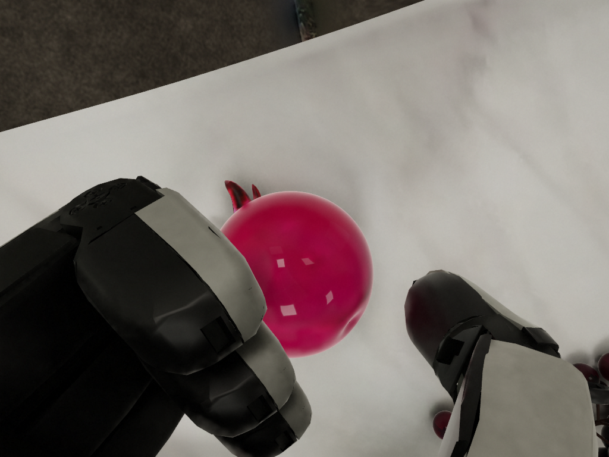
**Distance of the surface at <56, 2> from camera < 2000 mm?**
Yes

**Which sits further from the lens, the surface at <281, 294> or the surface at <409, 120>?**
The surface at <409, 120>

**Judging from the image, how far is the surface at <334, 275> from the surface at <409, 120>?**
104 mm

